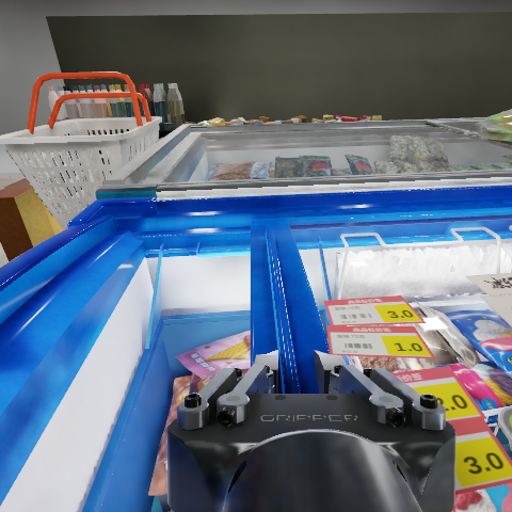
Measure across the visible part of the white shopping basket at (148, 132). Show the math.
Real span ~ 37.5 cm
Edges: (25, 179), (130, 78)
Span in the image = sqrt((130 - 25)**2 + (179 - 78)**2) = 146 px
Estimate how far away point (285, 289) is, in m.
0.30
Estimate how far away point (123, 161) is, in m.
0.85
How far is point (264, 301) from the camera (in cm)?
28.9
